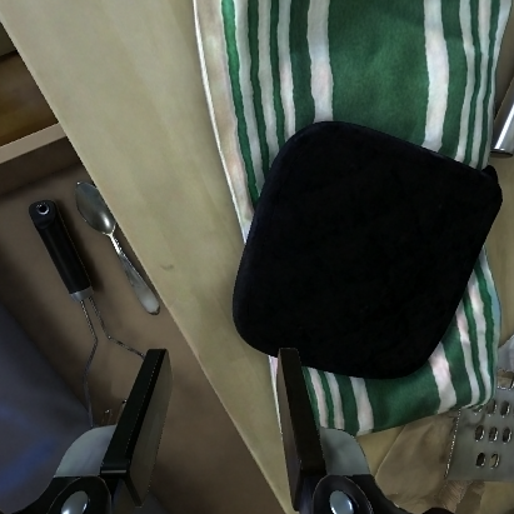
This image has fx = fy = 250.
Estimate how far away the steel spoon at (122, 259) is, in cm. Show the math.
True size ~ 19.8 cm
Opposite edges: (78, 182), (154, 315)
Apparent size = sqrt((154 - 78)**2 + (315 - 182)**2) = 153 px
Distance from the camera = focal length * true size / apparent size = 250 * 19.8 / 153 = 32.4 cm
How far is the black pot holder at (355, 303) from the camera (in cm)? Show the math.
True size ~ 15.7 cm
Opposite edges: (327, 371), (399, 138)
Apparent size = sqrt((399 - 327)**2 + (371 - 138)**2) = 244 px
Distance from the camera = focal length * true size / apparent size = 250 * 15.7 / 244 = 16.1 cm
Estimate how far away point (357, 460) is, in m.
0.064
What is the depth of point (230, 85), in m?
0.129
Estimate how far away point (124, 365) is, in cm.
37.4
